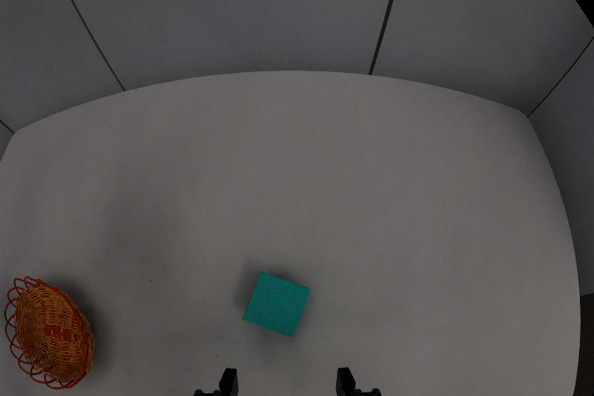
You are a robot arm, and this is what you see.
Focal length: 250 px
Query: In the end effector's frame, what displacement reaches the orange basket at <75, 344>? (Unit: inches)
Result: Left: 9.5 in, then down: 1.7 in, then forward: 2.1 in.
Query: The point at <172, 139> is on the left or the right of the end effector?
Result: Left.
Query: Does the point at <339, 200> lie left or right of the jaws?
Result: Right.
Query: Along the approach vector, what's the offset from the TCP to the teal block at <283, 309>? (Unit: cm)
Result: Approx. 4.2 cm.
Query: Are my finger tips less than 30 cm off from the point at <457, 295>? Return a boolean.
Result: True
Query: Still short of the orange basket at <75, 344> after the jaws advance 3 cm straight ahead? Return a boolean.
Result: True
